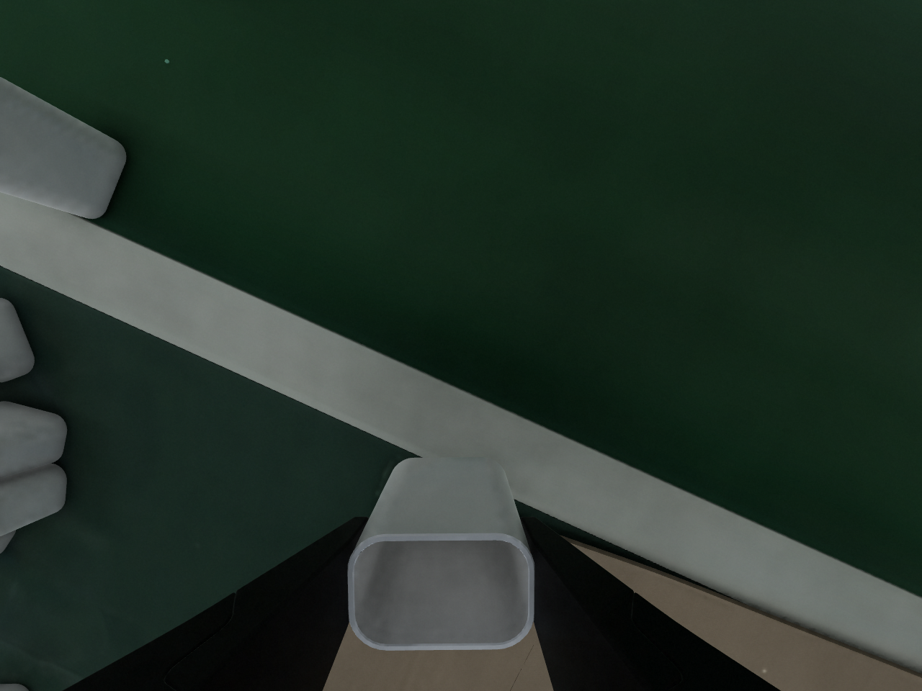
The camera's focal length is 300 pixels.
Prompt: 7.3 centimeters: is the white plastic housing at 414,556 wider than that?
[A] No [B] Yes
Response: A

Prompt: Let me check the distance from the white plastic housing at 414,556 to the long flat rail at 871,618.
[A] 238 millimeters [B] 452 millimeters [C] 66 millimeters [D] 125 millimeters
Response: A

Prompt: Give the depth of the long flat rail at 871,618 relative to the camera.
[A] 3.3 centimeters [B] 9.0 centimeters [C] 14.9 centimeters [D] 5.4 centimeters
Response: C

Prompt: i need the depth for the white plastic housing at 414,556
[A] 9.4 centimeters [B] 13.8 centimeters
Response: A

